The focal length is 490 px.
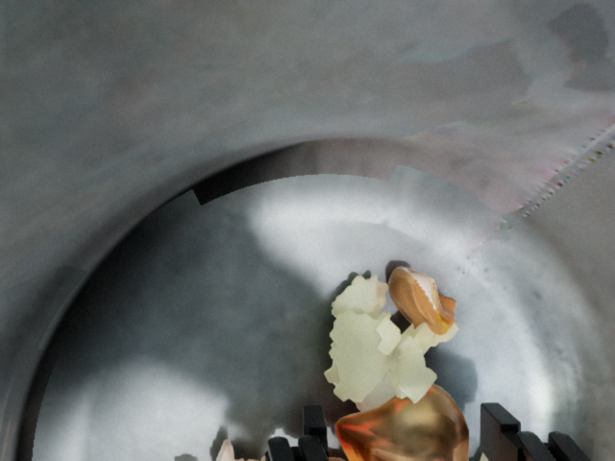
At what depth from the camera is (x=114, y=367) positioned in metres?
0.181

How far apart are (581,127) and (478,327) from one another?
11.7 centimetres

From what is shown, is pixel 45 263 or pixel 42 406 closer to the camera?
pixel 45 263

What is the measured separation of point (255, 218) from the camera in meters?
0.191

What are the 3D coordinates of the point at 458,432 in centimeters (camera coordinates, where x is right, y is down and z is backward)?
(5.5, 7.4, -18.1)

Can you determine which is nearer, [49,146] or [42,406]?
[49,146]

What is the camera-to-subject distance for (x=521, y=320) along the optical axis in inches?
8.55

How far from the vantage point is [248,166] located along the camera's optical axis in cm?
17.8

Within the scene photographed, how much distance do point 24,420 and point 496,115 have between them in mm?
175

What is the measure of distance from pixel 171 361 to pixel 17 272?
9.5cm

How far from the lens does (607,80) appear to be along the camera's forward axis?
0.298 ft

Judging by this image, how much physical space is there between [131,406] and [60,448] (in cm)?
2.7

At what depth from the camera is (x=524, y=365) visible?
219 millimetres

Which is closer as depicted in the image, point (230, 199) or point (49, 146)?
point (49, 146)

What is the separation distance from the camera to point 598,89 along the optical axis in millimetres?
96

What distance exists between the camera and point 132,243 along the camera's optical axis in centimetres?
17.4

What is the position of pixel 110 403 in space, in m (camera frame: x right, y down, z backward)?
(-0.072, 0.063, -0.181)
